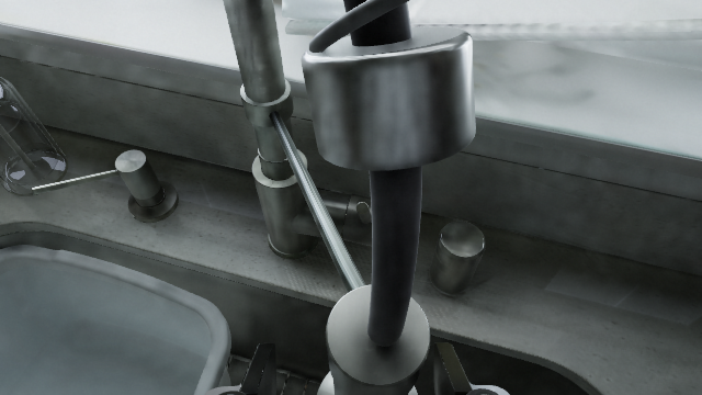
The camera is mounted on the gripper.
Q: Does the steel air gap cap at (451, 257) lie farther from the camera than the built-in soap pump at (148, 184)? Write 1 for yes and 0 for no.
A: 0
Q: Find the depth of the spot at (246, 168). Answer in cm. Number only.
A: 54.9
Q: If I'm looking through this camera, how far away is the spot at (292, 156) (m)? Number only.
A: 0.266
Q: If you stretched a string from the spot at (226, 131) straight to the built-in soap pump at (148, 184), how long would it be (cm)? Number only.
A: 9.5
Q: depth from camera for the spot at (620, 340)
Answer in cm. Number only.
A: 43.6
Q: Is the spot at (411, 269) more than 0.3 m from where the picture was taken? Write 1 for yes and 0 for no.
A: 0
